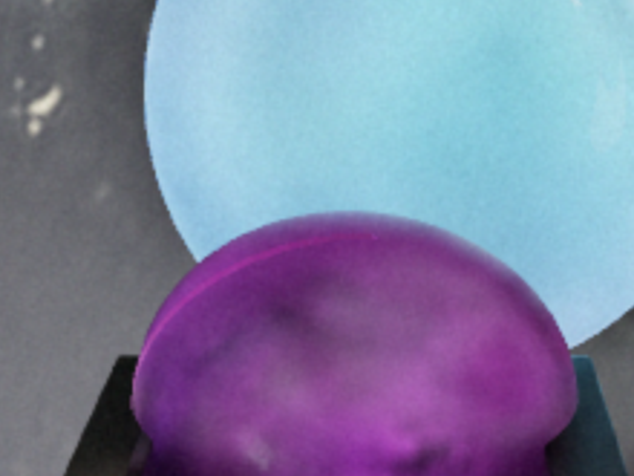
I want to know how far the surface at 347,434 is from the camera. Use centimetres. 13.4 centimeters
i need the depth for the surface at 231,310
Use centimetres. 14.2 centimeters
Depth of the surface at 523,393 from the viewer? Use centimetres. 13.9 centimeters
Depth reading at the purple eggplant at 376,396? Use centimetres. 13.4 centimeters
